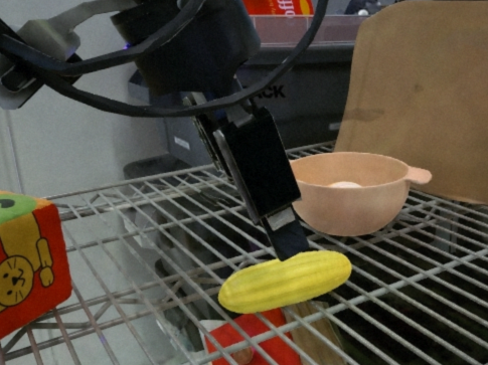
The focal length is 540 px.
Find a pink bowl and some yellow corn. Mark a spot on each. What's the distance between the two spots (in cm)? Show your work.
Pink bowl: pixel (340, 211), depth ≈ 47.1 cm
Yellow corn: pixel (324, 271), depth ≈ 38.4 cm
Offset across the image ≈ 4.5 cm
Depth offset = 47.1 − 38.4 = 8.7 cm
Straight-line distance = √(offset across the image² + depth offset²) = √(4.5² + 8.7²) = 9.8 cm
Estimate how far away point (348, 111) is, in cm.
72.3
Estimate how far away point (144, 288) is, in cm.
43.1
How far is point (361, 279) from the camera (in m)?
1.086
